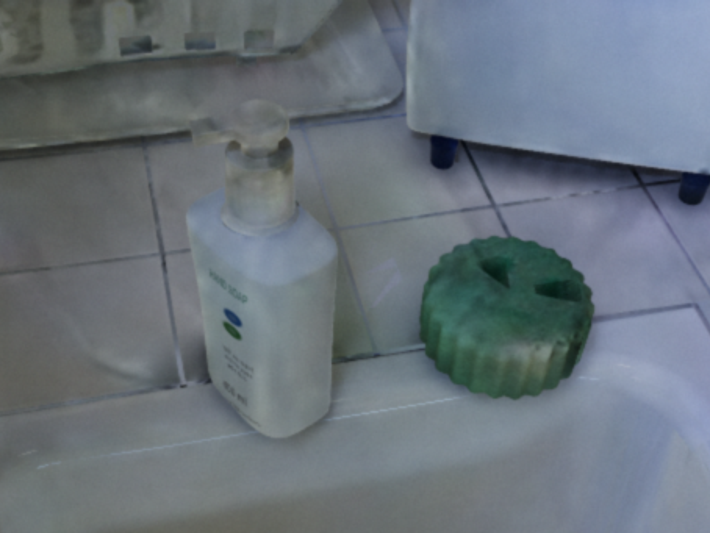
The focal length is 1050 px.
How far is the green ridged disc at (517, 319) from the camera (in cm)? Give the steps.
True size ~ 9.6 cm
Edges: (422, 298), (587, 336)
Size in pixels = sqrt((587 - 422)**2 + (336 - 298)**2) = 169 px
Distance = focal length * true size / size in pixels = 1050 * 9.6 / 169 = 59.6 cm
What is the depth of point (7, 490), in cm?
55.8
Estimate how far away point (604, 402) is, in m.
0.646
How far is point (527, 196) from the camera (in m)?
0.731
